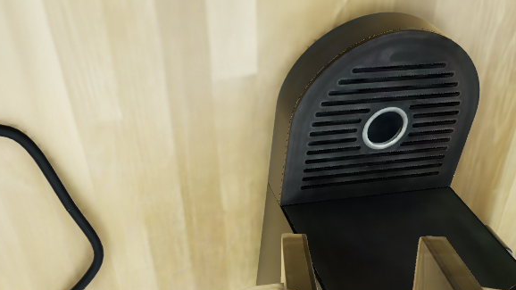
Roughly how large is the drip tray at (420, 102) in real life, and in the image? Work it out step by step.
Real size ≈ 12.3 cm
Edges: (275, 115), (479, 91)
Size in pixels = √((479 - 275)² + (115 - 91)²) = 205 px
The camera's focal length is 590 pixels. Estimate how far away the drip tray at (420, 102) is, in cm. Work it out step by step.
Depth = focal length × real size / size in pixels = 590 × 12.3 / 205 = 35.4 cm
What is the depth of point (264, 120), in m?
0.36
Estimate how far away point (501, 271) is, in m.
0.34
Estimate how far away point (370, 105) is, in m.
0.34
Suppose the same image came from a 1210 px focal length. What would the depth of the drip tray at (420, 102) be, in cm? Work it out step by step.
Depth = focal length × real size / size in pixels = 1210 × 12.3 / 205 = 72.6 cm
